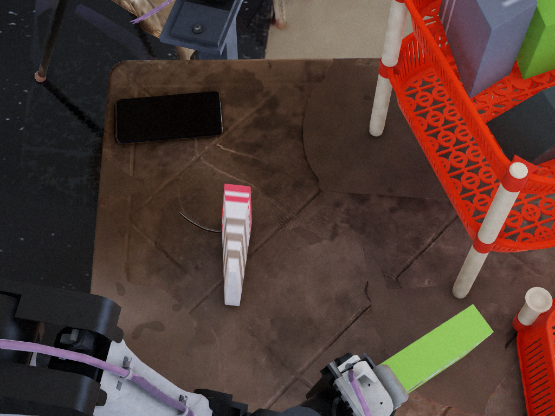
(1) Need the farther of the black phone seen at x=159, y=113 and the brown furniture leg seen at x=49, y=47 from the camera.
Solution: the brown furniture leg
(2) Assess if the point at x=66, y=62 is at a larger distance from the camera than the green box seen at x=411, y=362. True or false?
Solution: true
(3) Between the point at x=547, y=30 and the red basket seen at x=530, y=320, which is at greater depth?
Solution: the red basket seen at x=530, y=320
